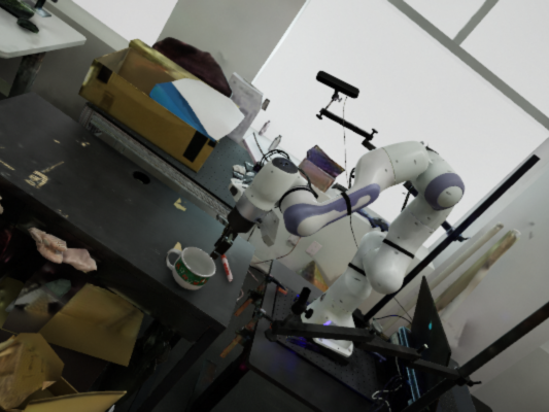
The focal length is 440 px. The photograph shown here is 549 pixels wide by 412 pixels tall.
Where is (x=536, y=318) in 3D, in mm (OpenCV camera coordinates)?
(645, 279, 1122)

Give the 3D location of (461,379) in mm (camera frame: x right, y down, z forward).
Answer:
(507, 470, 1223)

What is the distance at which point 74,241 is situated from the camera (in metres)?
1.30

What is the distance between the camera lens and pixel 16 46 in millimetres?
1843

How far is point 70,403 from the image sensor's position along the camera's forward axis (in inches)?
48.25

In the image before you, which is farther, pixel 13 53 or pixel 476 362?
pixel 13 53

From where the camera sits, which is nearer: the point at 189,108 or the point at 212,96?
the point at 189,108

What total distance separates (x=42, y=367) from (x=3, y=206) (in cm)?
48.5

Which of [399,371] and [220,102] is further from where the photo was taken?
[220,102]

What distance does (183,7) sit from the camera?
96.60 inches

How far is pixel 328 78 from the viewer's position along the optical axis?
5.424ft

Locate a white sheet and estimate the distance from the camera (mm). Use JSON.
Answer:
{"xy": [219, 119], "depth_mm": 1827}

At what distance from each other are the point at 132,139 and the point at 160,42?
0.60 m

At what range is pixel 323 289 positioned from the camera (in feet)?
9.79

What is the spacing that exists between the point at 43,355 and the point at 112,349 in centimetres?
24.3

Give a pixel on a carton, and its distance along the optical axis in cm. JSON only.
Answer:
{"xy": [121, 82], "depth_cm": 163.1}

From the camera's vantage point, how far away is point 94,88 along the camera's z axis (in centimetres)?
165.1

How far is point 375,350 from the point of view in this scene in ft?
3.28

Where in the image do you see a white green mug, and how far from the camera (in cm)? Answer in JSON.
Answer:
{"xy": [193, 259], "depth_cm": 141.9}

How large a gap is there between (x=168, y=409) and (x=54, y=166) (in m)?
1.14
